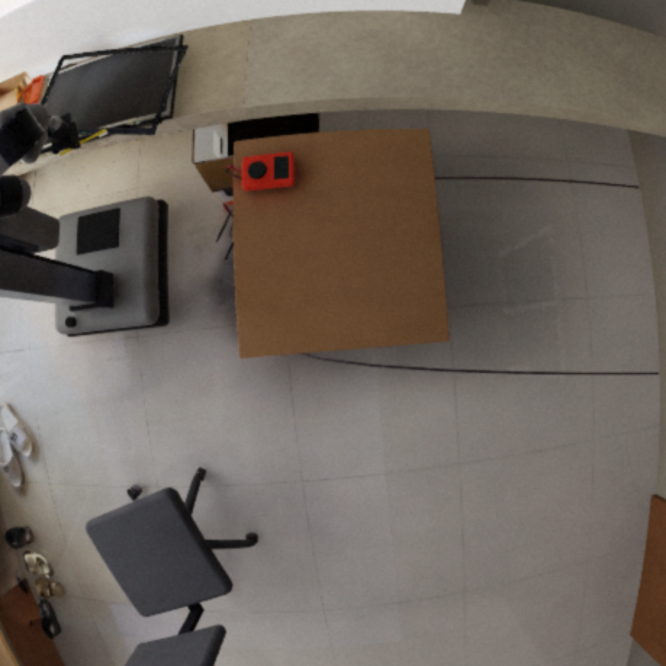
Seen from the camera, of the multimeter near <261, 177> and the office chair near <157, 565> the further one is the office chair.
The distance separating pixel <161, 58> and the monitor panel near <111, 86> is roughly 6.7 in.
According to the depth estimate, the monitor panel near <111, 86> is 39.4 in from the camera.
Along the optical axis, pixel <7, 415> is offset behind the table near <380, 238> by 23.3 in.
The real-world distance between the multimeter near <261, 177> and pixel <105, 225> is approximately 31.6 in.
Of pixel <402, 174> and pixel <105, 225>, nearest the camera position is pixel <402, 174>.
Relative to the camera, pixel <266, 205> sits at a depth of 40.0 in.
